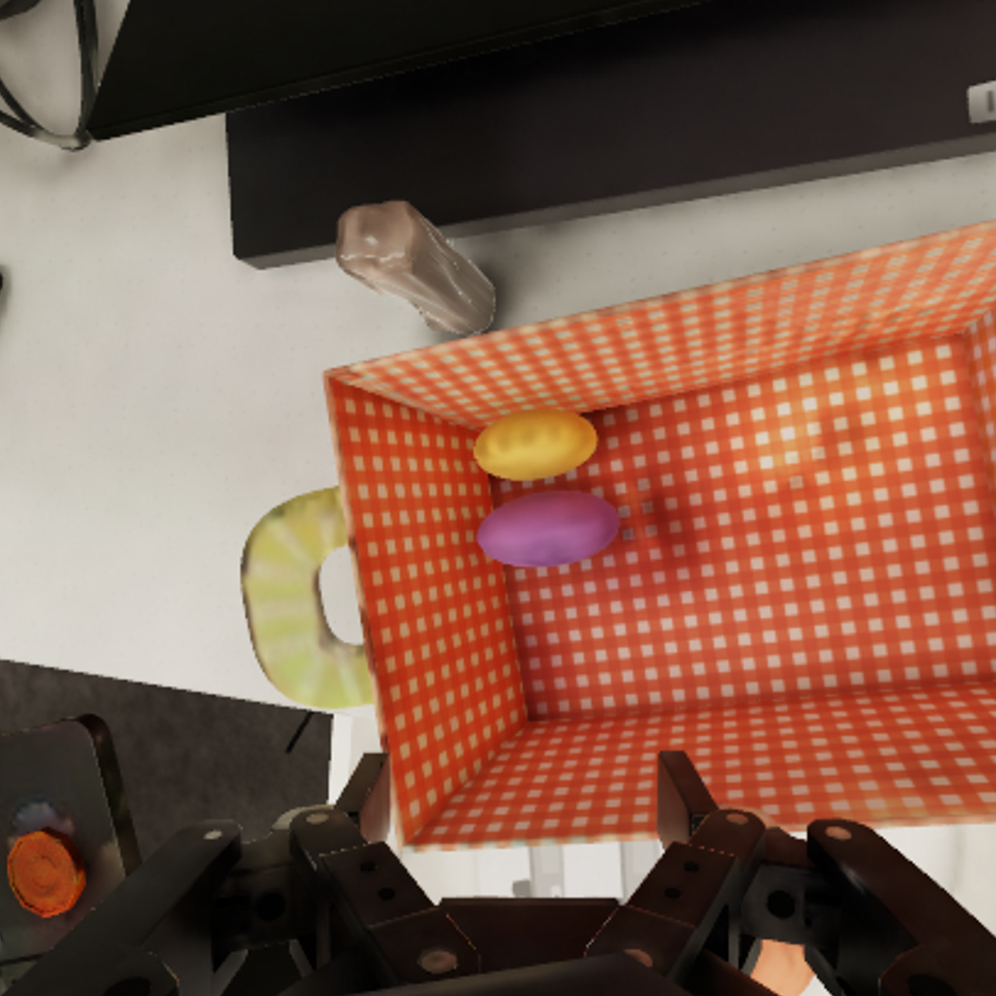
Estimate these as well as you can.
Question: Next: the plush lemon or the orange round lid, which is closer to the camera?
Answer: the plush lemon

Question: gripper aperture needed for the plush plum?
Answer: approximately 3.3 cm

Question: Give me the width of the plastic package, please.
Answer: approximately 3.0 cm

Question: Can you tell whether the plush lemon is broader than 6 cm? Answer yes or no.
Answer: no

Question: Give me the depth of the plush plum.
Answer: approximately 30.2 cm

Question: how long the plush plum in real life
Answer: approximately 5.8 cm

